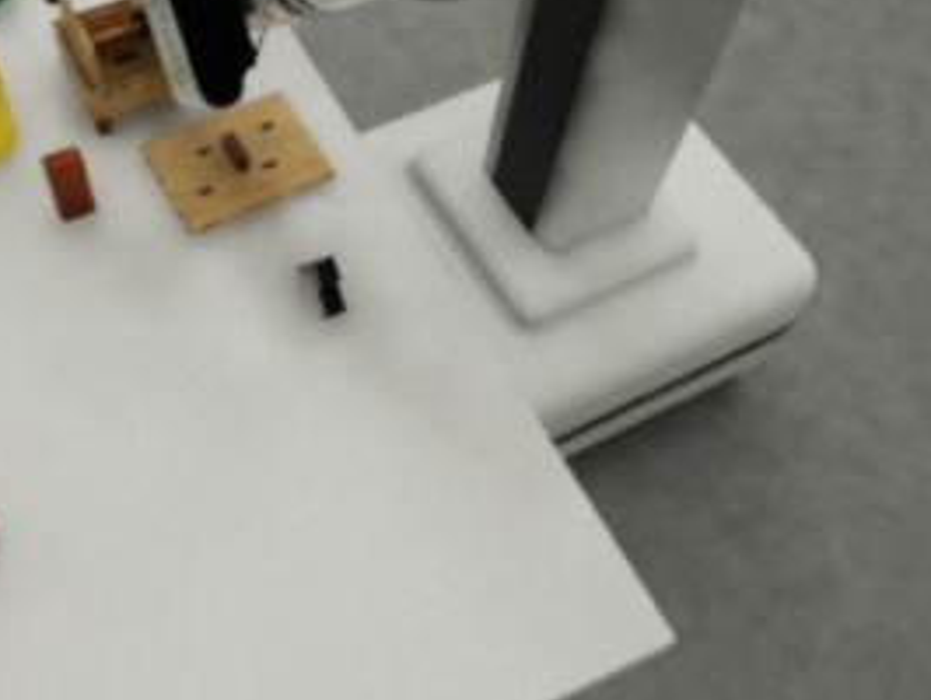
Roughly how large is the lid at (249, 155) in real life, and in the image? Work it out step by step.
Physical span ≈ 12.6 cm
Edge pixels: (164, 191), (307, 131)
Apparent span = √((307 − 164)² + (191 − 131)²) = 155 px
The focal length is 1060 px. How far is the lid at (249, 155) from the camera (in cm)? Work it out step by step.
Distance from the camera = focal length × physical span ÷ apparent span = 1060 × 12.6 ÷ 155 = 86.2 cm
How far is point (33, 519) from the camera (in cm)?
71.4
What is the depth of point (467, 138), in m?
1.383
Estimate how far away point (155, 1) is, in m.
0.632
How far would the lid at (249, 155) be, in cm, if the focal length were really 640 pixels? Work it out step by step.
Distance from the camera = focal length × physical span ÷ apparent span = 640 × 12.6 ÷ 155 = 52.0 cm
